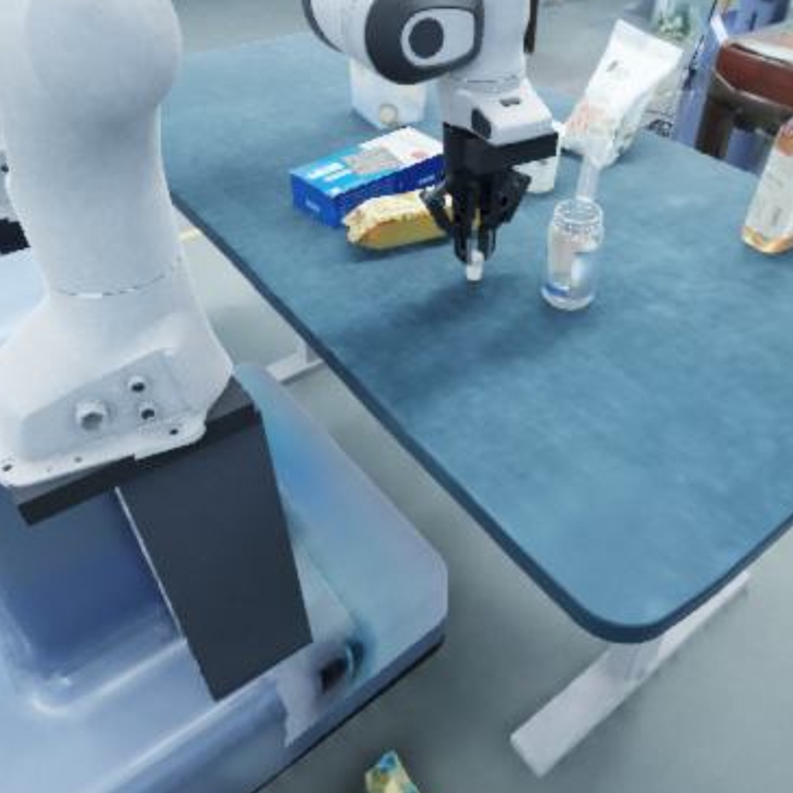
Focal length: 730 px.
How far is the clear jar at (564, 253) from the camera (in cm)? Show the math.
Physical span ~ 5.8 cm
Edges: (545, 251), (599, 258)
Span in pixels = sqrt((599 - 545)**2 + (258 - 251)**2) = 54 px
Depth = focal length * physical span / span in pixels = 730 * 5.8 / 54 = 78.4 cm
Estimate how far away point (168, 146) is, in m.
1.150
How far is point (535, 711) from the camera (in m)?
1.216
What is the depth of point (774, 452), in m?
0.657
